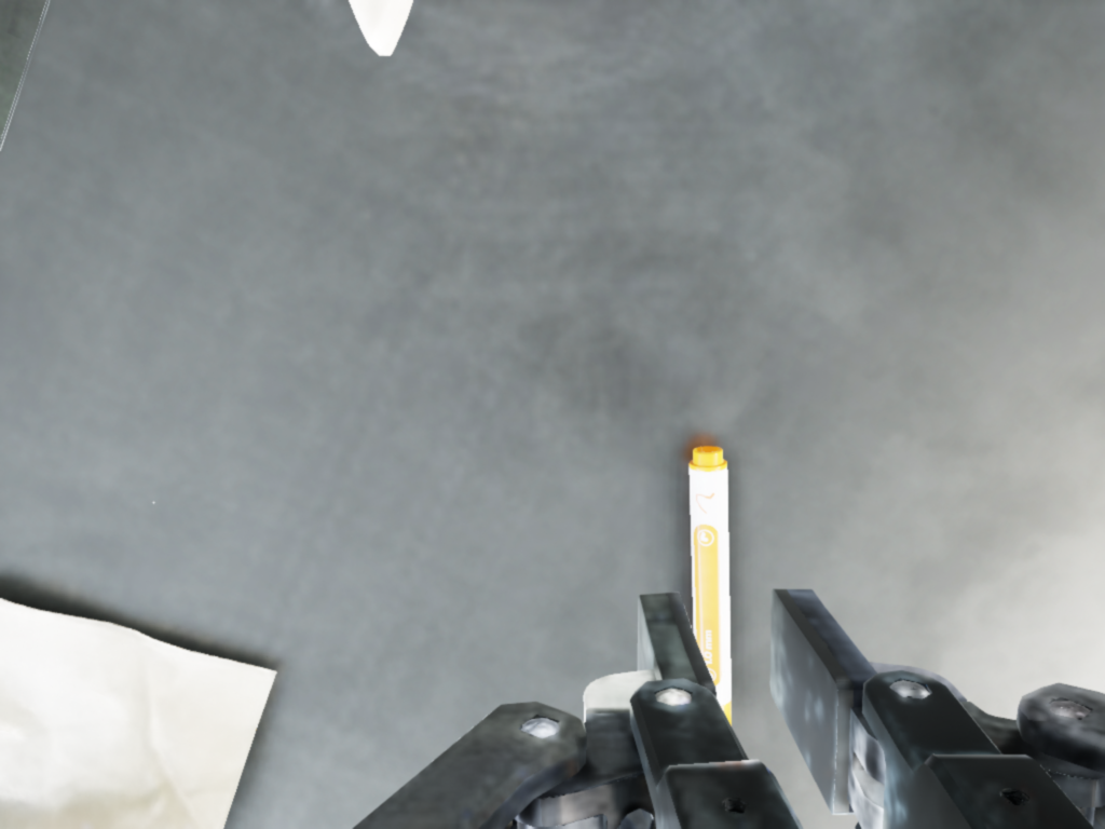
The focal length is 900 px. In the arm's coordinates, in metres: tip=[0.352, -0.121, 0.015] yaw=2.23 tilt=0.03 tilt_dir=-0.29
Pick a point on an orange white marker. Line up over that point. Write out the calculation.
Orange white marker: pixel (713, 582)
Spot straight below the gripper: (663, 493)
Gap right in the picture ~ 0.013 m
Gap up in the picture ~ -0.023 m
Picture right, in the arm's axes = (cos(yaw), sin(yaw)) = (cos(2.23), sin(2.23)) = (-0.612, 0.790)
Picture up, in the arm's axes = (-sin(yaw), cos(yaw)) = (-0.790, -0.612)
Move = gap right * picture right + gap up * picture up = 0.013 * (-0.612, 0.790) + (-0.023) * (-0.790, -0.612) = (0.010, 0.024) m
New position = tip + move = (0.352, -0.121) + (0.010, 0.024) = (0.362, -0.097) m
Distance to move = sqrt(0.010**2 + 0.024**2) = 0.026 m
Lined up already (within 0.02 m)? 0.026 >= 0.02, so no
